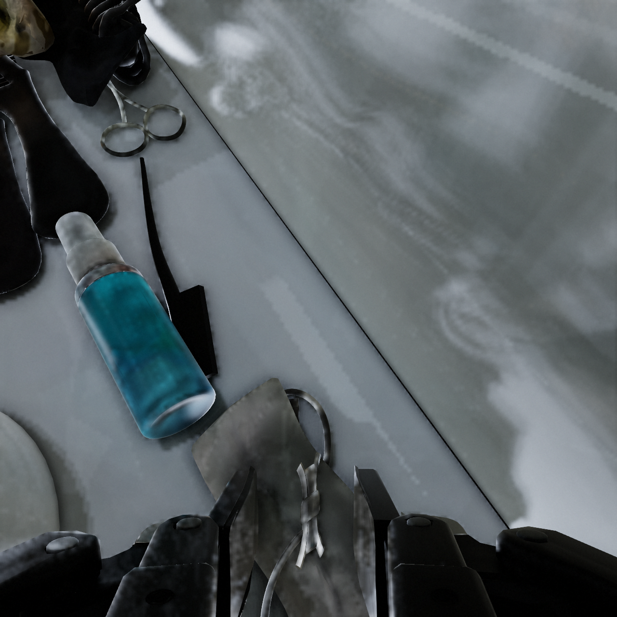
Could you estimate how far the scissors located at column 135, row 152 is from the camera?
23.2 cm
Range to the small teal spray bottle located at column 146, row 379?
14.4 cm
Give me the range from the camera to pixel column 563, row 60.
6.7 cm
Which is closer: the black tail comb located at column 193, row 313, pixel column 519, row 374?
Pixel column 519, row 374
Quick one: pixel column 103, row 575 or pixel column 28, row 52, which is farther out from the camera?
Pixel column 28, row 52
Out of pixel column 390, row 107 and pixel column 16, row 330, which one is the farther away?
Pixel column 16, row 330
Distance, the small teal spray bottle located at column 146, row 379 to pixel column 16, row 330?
7.8 cm
